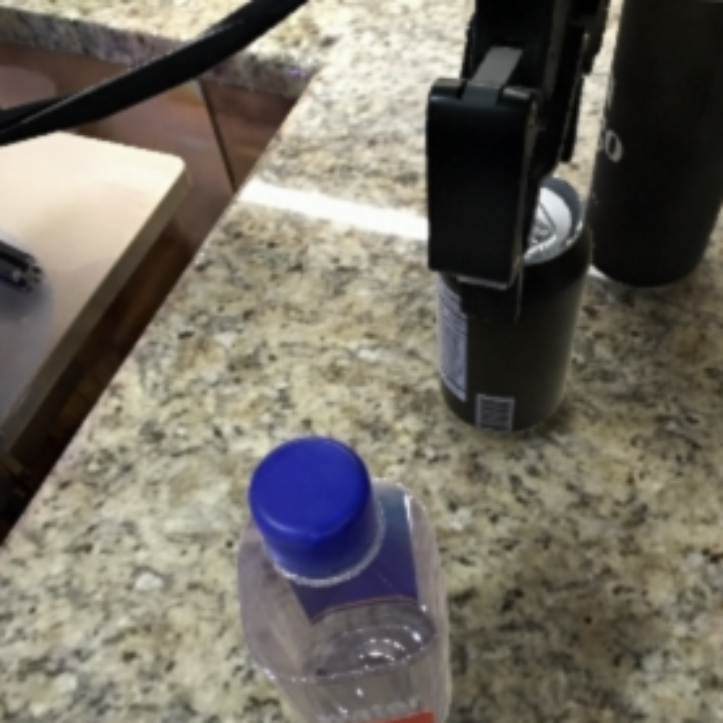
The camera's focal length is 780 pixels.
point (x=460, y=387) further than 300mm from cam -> Yes
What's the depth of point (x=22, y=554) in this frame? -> About 386mm
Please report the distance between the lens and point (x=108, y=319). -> About 1109mm
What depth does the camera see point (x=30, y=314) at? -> About 551mm
